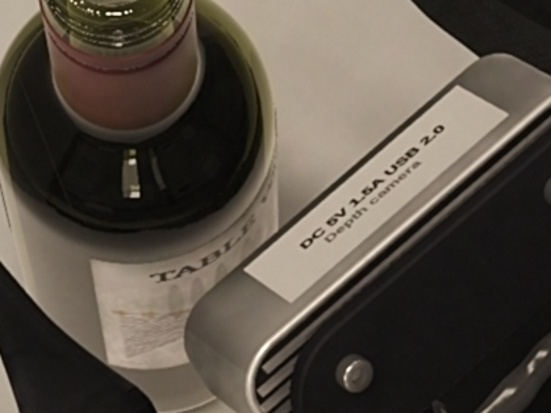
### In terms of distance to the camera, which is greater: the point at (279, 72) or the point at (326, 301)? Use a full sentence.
Between the point at (279, 72) and the point at (326, 301), the object deeper in the scene is the point at (279, 72).

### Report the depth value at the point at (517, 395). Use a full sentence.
The point at (517, 395) lies at roughly 60 cm from the camera.

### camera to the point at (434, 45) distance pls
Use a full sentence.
The point at (434, 45) appears at a camera distance of 95 cm.

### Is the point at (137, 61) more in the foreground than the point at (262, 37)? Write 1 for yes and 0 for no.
1

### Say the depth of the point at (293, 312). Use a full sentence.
From the viewpoint of this photo, the point at (293, 312) is 59 cm away.

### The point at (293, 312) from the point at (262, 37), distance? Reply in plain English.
Straight-line distance, the point at (293, 312) to the point at (262, 37): 37 cm.

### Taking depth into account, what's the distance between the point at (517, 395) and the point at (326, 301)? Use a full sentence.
From the point at (517, 395) to the point at (326, 301) it is 4 cm.

